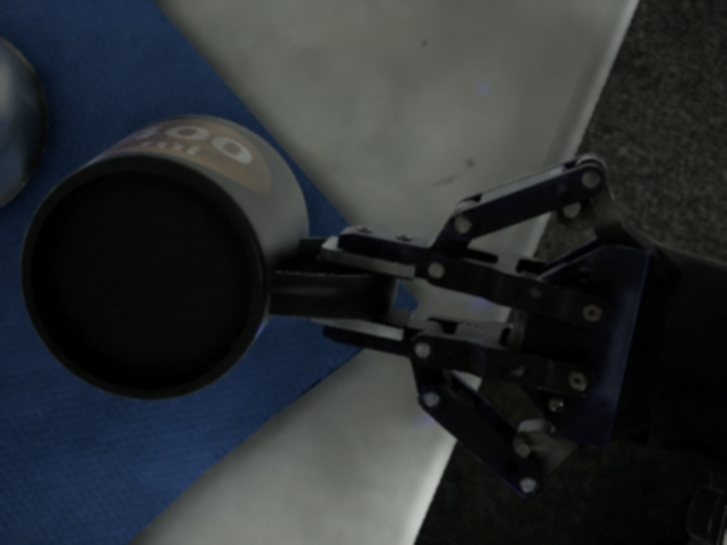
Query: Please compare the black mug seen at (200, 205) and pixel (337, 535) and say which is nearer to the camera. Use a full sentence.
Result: The nearer to the camera, of the black mug seen at (200, 205) and pixel (337, 535), is the black mug seen at (200, 205).
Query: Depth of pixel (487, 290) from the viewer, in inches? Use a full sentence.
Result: The camera depth at pixel (487, 290) is 21.3 in.
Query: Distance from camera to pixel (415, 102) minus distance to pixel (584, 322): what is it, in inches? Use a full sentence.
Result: The range offset of pixel (415, 102) beyond pixel (584, 322) is 4.3 in.
